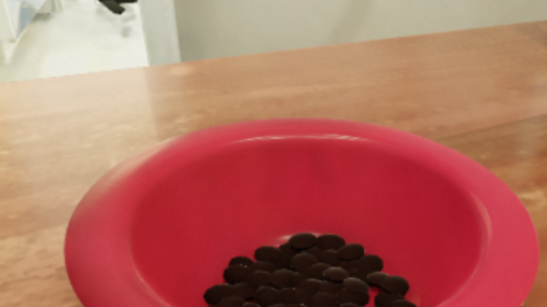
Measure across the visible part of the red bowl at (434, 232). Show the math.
Actual size ≈ 14.6 cm
Edge pixels: (63, 254), (539, 254)
Size in the image = 539 - 63 = 476 px
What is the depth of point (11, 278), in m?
0.229
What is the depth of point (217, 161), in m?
0.232
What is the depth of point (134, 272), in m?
0.167
